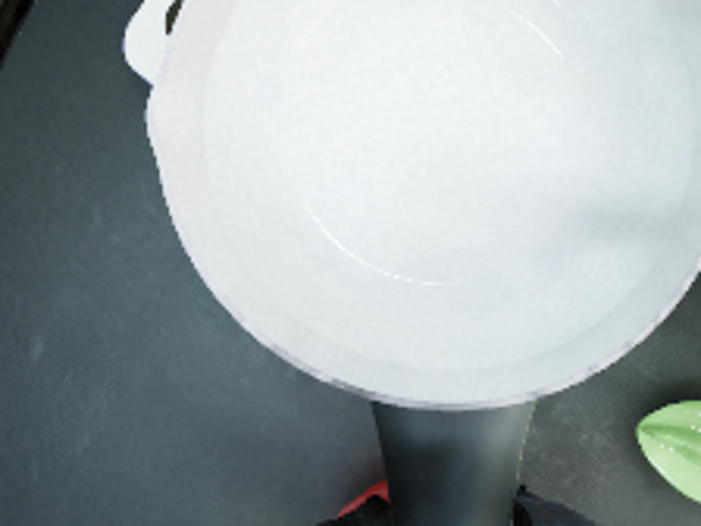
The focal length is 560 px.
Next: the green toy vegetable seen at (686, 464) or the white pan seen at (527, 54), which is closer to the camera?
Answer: The white pan
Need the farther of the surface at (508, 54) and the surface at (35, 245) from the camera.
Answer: The surface at (35, 245)
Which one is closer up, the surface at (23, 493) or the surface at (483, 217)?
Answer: The surface at (483, 217)
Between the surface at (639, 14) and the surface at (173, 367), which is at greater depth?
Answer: The surface at (173, 367)
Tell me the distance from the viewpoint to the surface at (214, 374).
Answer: 0.279 meters
